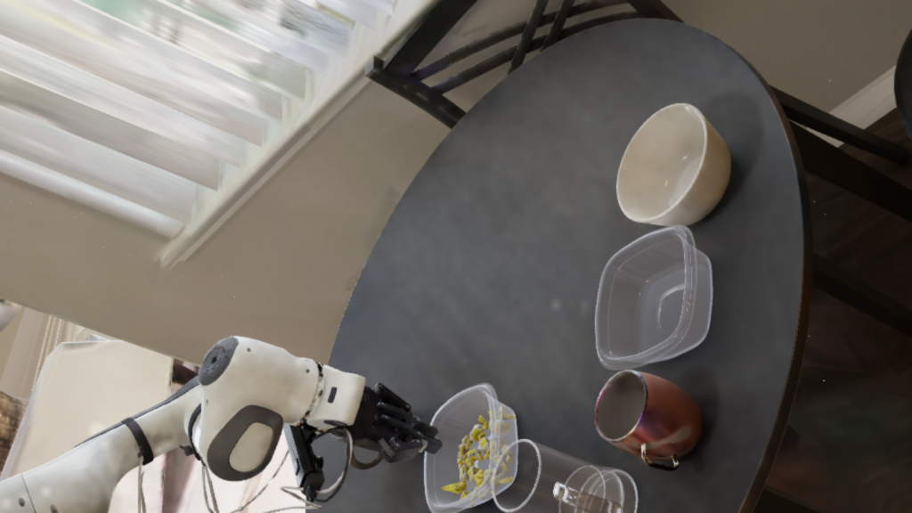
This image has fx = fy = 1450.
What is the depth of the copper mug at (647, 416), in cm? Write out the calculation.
Actual size ≈ 12.6 cm
Edges: (601, 390), (695, 444)
Apparent size = sqrt((695 - 601)^2 + (444 - 390)^2) = 108 px
Depth = focal length * actual size / apparent size = 1450 * 12.6 / 108 = 169.2 cm
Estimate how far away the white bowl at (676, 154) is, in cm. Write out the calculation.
Actual size ≈ 15.6 cm
Edges: (627, 216), (715, 129)
Apparent size = sqrt((715 - 627)^2 + (216 - 129)^2) = 124 px
Depth = focal length * actual size / apparent size = 1450 * 15.6 / 124 = 182.4 cm
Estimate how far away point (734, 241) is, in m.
1.78
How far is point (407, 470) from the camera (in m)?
2.18
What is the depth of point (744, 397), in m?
1.67
